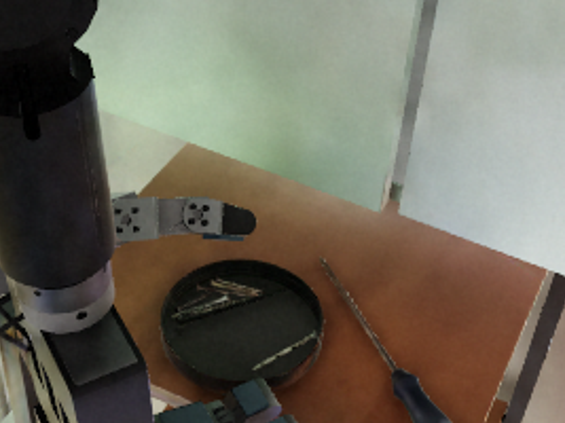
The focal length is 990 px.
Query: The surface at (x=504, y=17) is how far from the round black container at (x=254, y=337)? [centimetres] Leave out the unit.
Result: 31.3
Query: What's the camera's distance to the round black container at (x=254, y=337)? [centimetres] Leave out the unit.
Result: 74.4
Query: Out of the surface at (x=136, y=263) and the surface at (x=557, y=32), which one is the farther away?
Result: surface at (x=136, y=263)
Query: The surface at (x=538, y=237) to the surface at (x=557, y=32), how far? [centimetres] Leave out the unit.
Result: 14.7
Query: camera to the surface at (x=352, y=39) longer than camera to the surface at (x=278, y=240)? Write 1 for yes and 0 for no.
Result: 0
